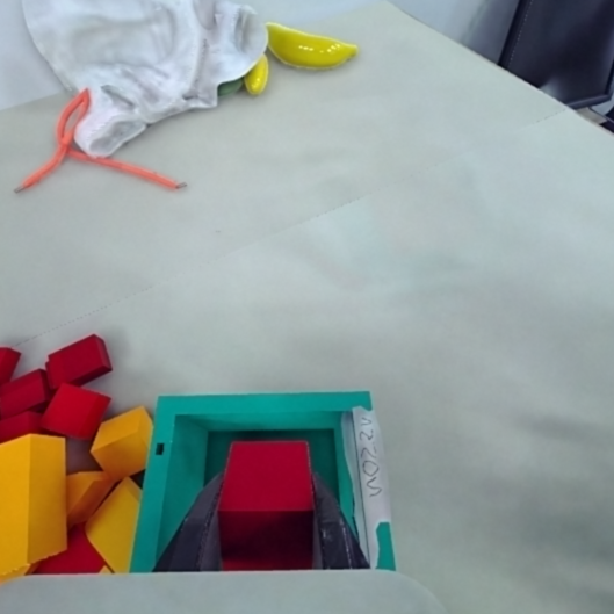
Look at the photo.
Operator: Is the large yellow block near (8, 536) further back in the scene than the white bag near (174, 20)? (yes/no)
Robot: No.
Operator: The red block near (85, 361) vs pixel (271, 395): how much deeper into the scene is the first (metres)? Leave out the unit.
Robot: 0.064
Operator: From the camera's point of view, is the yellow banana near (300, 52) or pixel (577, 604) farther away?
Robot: yellow banana near (300, 52)
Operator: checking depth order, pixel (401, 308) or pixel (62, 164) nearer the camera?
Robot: pixel (401, 308)
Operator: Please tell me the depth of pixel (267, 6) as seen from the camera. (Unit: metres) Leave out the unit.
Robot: 0.505
